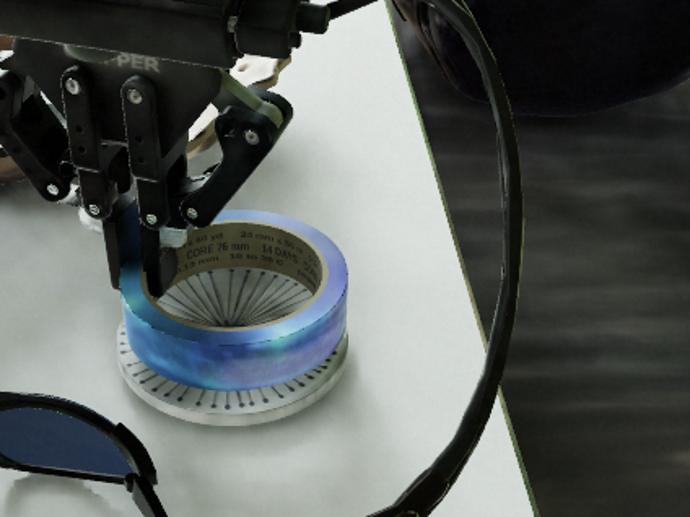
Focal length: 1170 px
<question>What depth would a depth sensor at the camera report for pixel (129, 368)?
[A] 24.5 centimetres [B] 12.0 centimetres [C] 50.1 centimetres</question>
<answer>[C] 50.1 centimetres</answer>
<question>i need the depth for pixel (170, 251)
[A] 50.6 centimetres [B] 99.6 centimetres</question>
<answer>[A] 50.6 centimetres</answer>
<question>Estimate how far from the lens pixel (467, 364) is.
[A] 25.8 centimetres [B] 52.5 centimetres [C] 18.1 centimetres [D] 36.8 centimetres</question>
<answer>[B] 52.5 centimetres</answer>
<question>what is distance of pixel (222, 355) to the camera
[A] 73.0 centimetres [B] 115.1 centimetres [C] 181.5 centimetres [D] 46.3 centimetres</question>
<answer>[D] 46.3 centimetres</answer>
